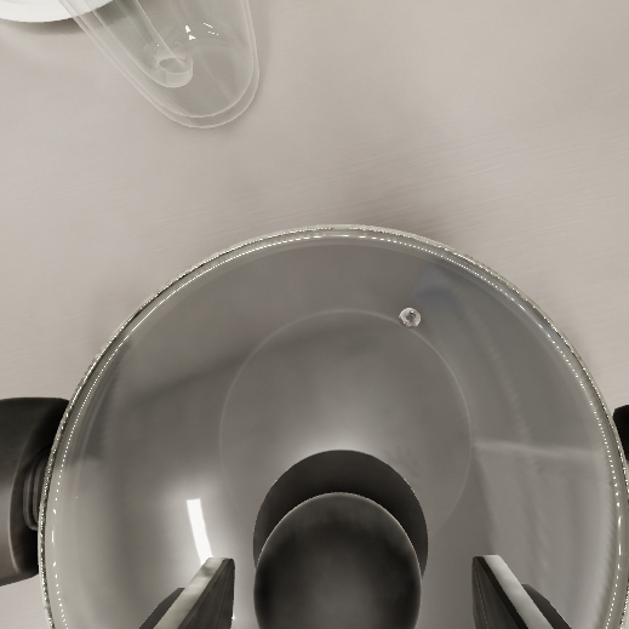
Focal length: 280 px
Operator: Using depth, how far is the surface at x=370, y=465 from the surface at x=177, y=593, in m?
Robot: Around 0.060 m.
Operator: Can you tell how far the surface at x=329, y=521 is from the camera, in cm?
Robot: Estimated at 7.0 cm.
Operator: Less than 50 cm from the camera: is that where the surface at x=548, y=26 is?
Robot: Yep
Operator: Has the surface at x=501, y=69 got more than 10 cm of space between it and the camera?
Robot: Yep
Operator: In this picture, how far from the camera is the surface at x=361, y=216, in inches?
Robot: The depth is 9.8 in.
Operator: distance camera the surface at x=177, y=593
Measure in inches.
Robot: I'd say 2.8 in.
